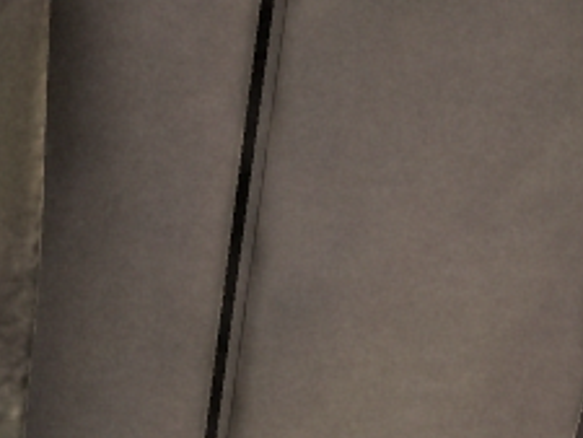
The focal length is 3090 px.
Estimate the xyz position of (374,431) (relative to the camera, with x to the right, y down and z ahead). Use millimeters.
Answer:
(11, 29, 424)

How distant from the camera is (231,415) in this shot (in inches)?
16.63

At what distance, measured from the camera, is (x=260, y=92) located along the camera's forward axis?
39.8cm

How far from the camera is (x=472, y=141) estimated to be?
38.3 centimetres

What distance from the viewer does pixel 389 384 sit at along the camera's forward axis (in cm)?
41.7

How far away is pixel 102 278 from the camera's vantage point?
399 mm

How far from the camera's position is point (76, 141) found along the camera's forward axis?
1.248 ft

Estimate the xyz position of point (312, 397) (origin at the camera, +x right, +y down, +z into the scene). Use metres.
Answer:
(0.003, 0.024, 0.419)

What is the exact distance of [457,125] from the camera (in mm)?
381

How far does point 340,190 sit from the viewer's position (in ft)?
1.277

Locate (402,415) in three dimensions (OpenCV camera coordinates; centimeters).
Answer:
(1.5, 2.7, 42.2)

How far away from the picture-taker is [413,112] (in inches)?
14.92
